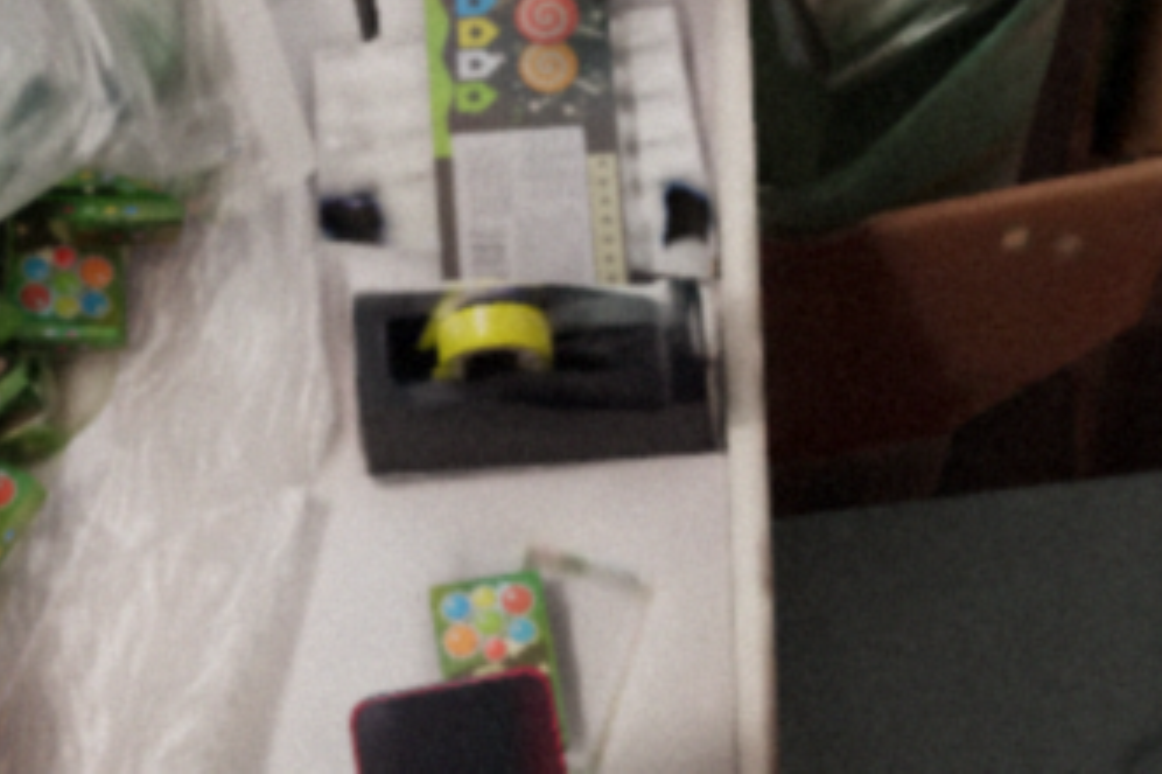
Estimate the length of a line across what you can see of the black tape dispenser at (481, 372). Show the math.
Physical size ~ 14.8 cm
Opposite edges: (353, 381), (713, 358)
Size in the image = sqrt((713 - 353)**2 + (381 - 358)**2) = 361 px
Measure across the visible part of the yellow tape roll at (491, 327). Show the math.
Physical size ~ 4.7 cm
Opposite edges: (438, 334), (552, 338)
Size in the image = sqrt((552 - 438)**2 + (338 - 334)**2) = 114 px
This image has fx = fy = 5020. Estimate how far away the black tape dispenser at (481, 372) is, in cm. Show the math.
Distance from the camera = focal length * physical size / size in the image = 5020 * 14.8 / 361 = 205.8 cm
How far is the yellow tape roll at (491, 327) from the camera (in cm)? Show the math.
Distance from the camera = focal length * physical size / size in the image = 5020 * 4.7 / 114 = 207.0 cm
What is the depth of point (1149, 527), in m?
2.515
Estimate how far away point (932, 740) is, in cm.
246.5
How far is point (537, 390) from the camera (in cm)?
206.8
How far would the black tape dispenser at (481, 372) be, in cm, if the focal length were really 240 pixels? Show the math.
Distance from the camera = focal length * physical size / size in the image = 240 * 14.8 / 361 = 9.8 cm
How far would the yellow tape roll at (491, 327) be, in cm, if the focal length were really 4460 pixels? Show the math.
Distance from the camera = focal length * physical size / size in the image = 4460 * 4.7 / 114 = 183.9 cm
